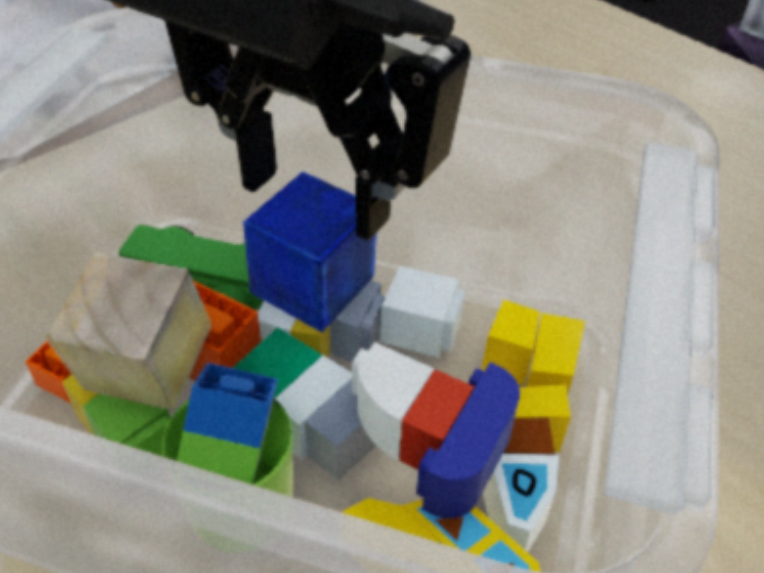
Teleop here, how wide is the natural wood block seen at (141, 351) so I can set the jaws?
approx. 0.069 m
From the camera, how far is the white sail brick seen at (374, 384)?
approx. 0.348 m
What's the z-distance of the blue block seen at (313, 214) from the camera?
approx. 0.398 m
